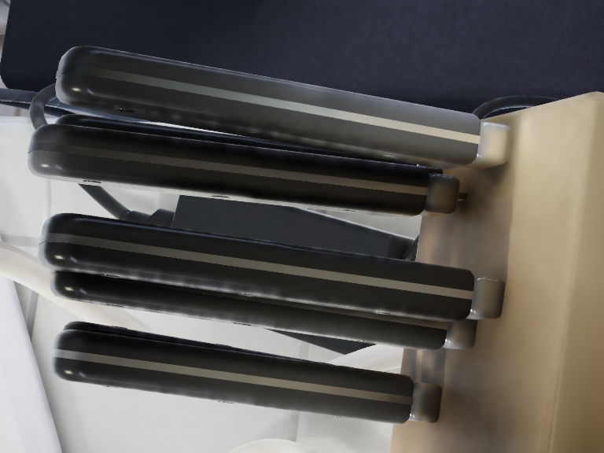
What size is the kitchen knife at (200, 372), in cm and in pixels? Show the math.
Physical size ≈ 10.1 cm
Edges: (51, 352), (440, 405)
Size in pixels = sqrt((440 - 51)^2 + (405 - 352)^2) = 393 px
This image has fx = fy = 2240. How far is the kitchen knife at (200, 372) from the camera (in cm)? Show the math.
Distance from the camera = focal length * physical size / size in pixels = 2240 * 10.1 / 393 = 57.6 cm
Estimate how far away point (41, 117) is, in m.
0.965
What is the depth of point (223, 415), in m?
0.882
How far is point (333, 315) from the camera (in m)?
0.552
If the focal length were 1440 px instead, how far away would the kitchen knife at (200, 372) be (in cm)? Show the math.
Distance from the camera = focal length * physical size / size in pixels = 1440 * 10.1 / 393 = 37.0 cm
